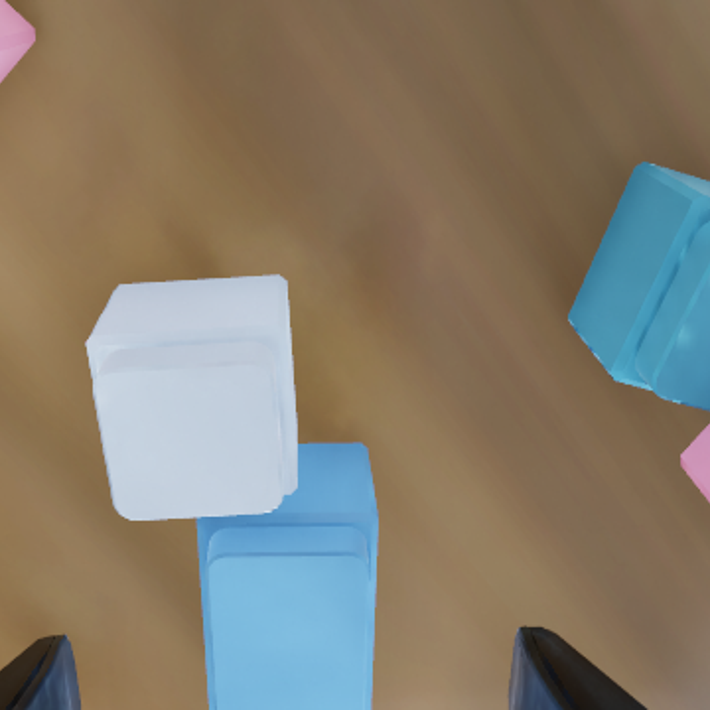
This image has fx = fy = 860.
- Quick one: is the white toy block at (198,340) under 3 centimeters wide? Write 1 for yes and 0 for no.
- 1
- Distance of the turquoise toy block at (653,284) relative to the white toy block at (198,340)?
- Looks like 4.5 centimeters.
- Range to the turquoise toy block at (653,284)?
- The depth is 8.4 centimeters.
